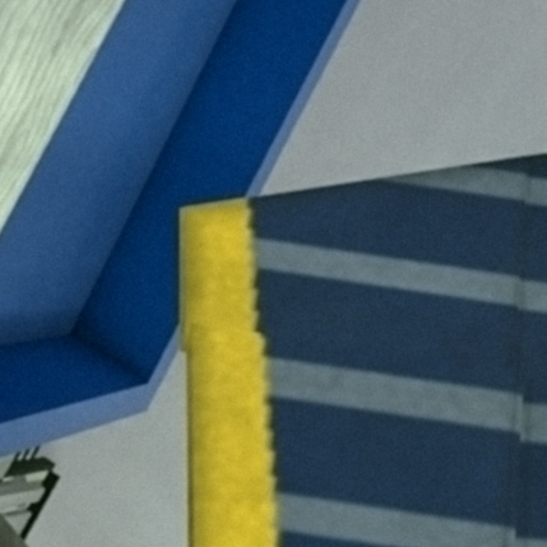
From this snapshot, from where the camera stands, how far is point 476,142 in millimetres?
802

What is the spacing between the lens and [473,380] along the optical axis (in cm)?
24.6

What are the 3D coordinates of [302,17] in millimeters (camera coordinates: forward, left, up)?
(696, -16, 137)

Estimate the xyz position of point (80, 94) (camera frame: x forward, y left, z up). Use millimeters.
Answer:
(607, 90, 83)

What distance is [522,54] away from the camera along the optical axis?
79.8cm

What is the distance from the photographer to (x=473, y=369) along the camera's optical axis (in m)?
0.247

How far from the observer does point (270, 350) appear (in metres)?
0.248

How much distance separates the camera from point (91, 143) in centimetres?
64.3

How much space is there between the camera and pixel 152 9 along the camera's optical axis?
626 mm

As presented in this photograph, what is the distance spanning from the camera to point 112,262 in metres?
0.735

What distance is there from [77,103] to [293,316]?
379 millimetres

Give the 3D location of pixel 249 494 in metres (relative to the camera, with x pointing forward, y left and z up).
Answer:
(0.235, 0.004, -0.040)

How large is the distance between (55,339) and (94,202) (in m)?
0.090

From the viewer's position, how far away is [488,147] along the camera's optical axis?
79.9cm
